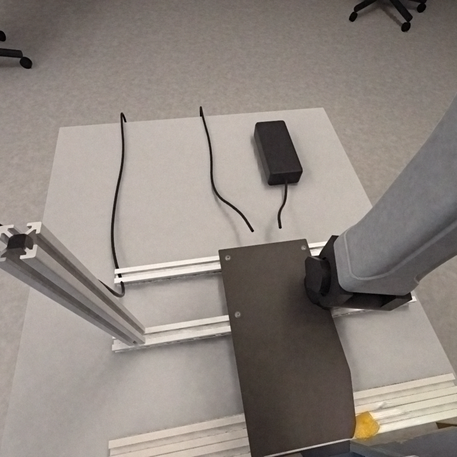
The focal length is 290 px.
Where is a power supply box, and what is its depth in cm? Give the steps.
Position in the image: (281, 166)
Opposite edges: (260, 157), (294, 147)
Apparent span = √((294 - 260)² + (157 - 147)²) = 35 px
True span ≈ 6.2 cm
Distance from the camera = focal length · true span / apparent span = 290 · 6.2 / 35 = 51.4 cm
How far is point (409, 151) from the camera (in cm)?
143.4
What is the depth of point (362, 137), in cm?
147.2
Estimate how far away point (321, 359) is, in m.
0.348
